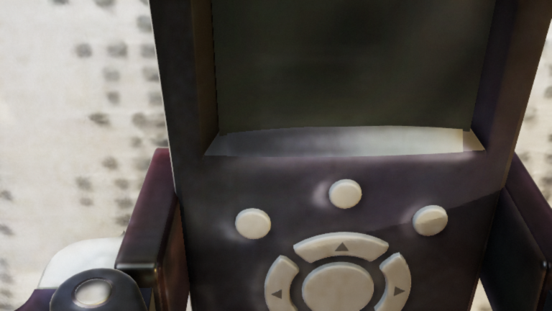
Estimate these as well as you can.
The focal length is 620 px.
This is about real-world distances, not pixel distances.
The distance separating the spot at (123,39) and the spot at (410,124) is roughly 0.093 m.
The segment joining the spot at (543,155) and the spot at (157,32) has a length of 0.132 m.
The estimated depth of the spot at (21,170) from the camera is 0.183 m.
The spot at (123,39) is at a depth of 0.163 m.
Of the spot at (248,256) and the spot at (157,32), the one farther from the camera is the spot at (248,256).
